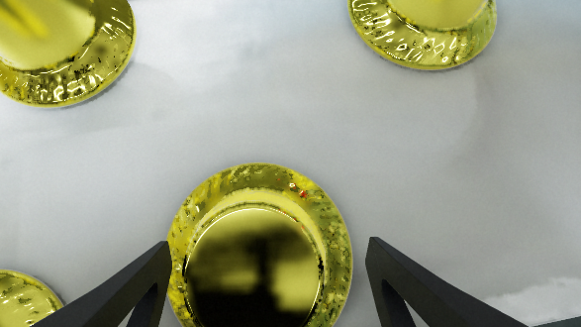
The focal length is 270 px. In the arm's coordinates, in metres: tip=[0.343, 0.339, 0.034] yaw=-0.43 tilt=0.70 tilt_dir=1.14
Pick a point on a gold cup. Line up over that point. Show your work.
Gold cup: at (44, 17)
Going straight down, the gripper lands at: (267, 242)
Error right in the image ≈ -0.120 m
Error up in the image ≈ 0.117 m
Image right, in the arm's axes = (cos(yaw), sin(yaw)) = (cos(-0.43), sin(-0.43)) = (0.909, -0.417)
Image up, in the arm's axes = (-sin(yaw), cos(yaw)) = (0.417, 0.909)
Move = error right × image right + error up × image up = -0.120 × (0.909, -0.417) + 0.117 × (0.417, 0.909) = (-0.060, 0.156) m
Goal = tip + move = (0.343, 0.339) + (-0.060, 0.156) = (0.283, 0.495) m
Length of the move = √((-0.060)² + 0.156²) = 0.167 m
Lined up before moving (within 0.02 m)? 0.167 ≥ 0.02, so no
